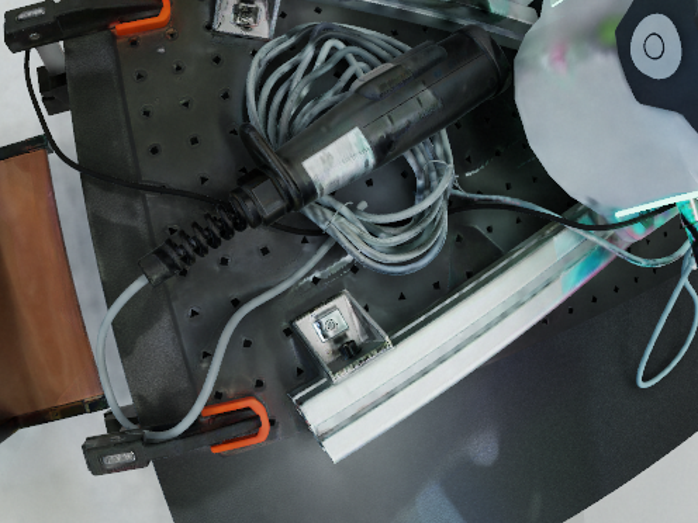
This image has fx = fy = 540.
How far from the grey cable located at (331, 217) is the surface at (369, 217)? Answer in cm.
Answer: 2.2 cm.
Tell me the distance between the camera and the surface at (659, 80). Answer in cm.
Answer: 21.5 cm.
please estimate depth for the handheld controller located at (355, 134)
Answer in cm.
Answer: 28.4 cm.
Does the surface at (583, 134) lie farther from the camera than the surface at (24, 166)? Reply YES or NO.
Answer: NO.
